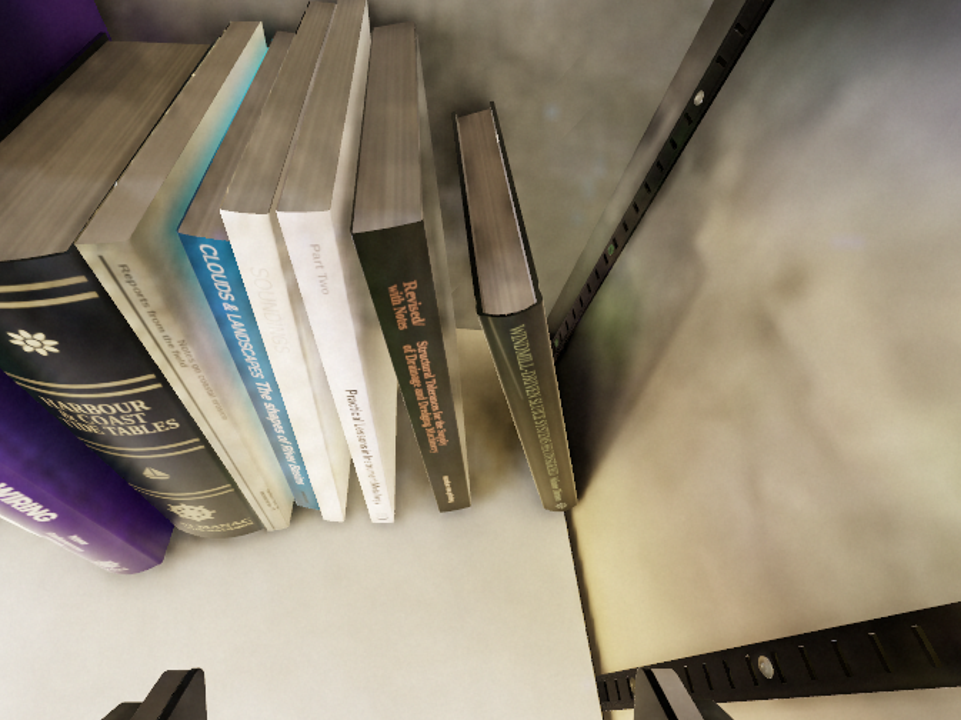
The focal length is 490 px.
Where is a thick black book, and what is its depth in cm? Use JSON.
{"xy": [52, 343], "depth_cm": 15.1}
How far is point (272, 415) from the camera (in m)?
0.226
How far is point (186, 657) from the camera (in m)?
0.261
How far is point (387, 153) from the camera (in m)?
0.169
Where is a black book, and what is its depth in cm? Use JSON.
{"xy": [539, 433], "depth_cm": 24.4}
